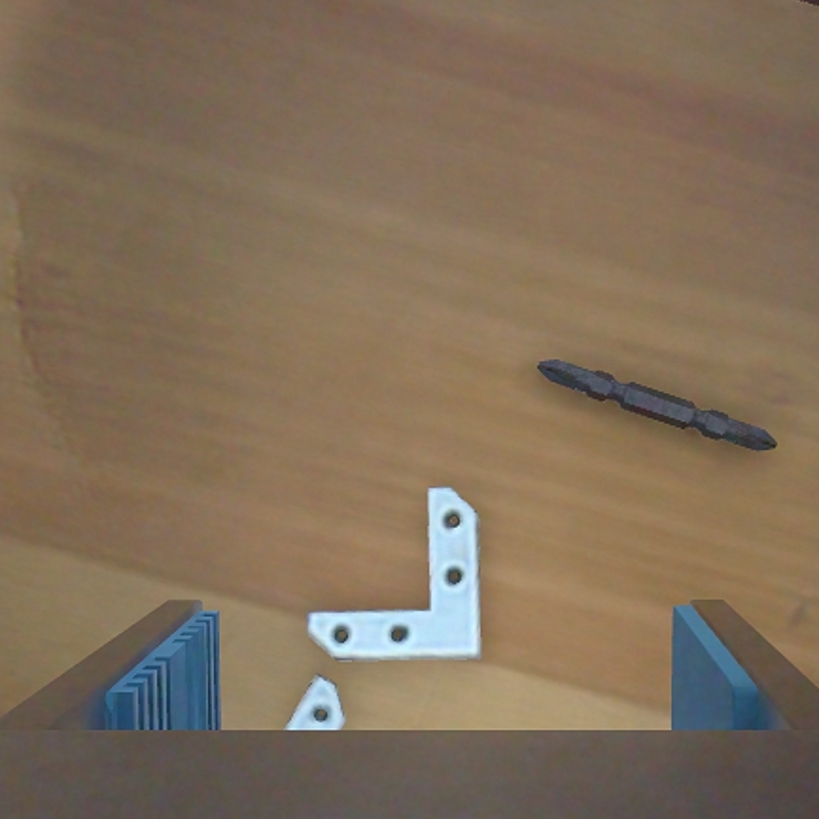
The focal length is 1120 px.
<question>Need to know: does aligning with the point at <341, 638> require a leftward move of the jaws?</question>
<answer>yes</answer>
<question>Along the approach vector, what's the offset from the TCP to the point at <434, 611>? Round it.</question>
<answer>11 centimetres along the approach axis.</answer>
<question>Is the separation between the point at <437, 498> and the tool tip below 5.8 centimetres?</question>
<answer>no</answer>
<question>Estimate depth: the point at <341, 638>. Round it.</question>
<answer>Close to 29 centimetres.</answer>
<question>Are the gripper and the point at <434, 611> aligned to within 4 centimetres?</question>
<answer>yes</answer>
